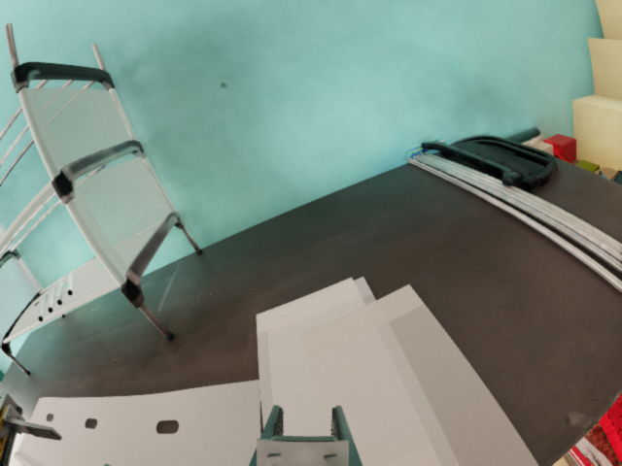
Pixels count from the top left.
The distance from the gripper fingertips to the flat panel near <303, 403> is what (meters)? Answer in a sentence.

Right now, the flat panel near <303, 403> is 0.074 meters from the gripper tips.

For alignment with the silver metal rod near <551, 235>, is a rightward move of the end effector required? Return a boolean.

True

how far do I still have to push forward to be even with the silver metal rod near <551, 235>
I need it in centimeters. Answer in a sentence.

The along-axis distance from the fingertips to the silver metal rod near <551, 235> works out to 7.7 centimeters.

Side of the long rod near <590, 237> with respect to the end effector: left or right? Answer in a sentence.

The lateral correction needed for the long rod near <590, 237> is to the right.

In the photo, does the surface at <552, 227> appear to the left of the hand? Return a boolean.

False

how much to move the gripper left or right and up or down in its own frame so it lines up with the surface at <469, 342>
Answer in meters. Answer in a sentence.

Move the gripper 0.155 meters to the right and 0.033 meters up.

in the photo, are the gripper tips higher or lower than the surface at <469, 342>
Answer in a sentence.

In the photo, the gripper tips appear lower than the surface at <469, 342>.

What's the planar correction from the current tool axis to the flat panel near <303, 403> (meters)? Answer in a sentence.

The gripper should go 0.005 meters to the left and 0.023 meters down.

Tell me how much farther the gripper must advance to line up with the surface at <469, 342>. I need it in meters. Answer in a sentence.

Only counting the approach direction, the surface at <469, 342> is forward of the fingertip plane by 0.053 meters.

